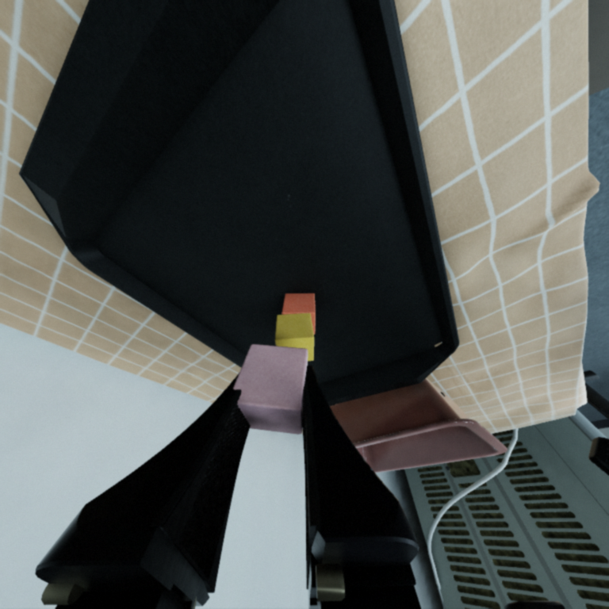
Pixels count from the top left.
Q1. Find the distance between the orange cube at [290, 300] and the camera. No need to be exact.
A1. ~20 cm

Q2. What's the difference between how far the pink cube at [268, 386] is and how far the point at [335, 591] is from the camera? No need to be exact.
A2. ~5 cm

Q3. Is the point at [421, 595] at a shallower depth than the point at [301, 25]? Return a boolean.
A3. false

